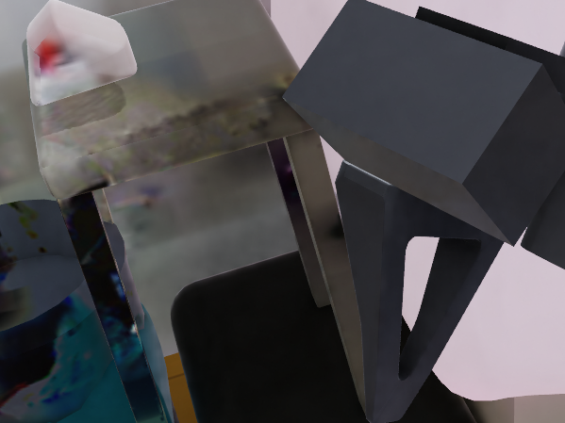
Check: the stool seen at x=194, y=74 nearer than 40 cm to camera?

no

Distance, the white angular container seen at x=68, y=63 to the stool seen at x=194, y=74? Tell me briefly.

I'd say 12.2 cm.

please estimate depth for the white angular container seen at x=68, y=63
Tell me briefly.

Looks like 79.2 cm.

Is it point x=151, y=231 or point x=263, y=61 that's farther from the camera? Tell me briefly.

I'd go with point x=151, y=231.

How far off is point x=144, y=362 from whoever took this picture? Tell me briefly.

About 94.9 cm from the camera.

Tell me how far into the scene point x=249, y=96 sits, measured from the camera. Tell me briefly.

Somewhere near 82.6 cm.

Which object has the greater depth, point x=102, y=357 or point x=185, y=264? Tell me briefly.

Point x=185, y=264 is the more distant one.

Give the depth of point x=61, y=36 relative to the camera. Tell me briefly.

Maybe 78.0 cm.

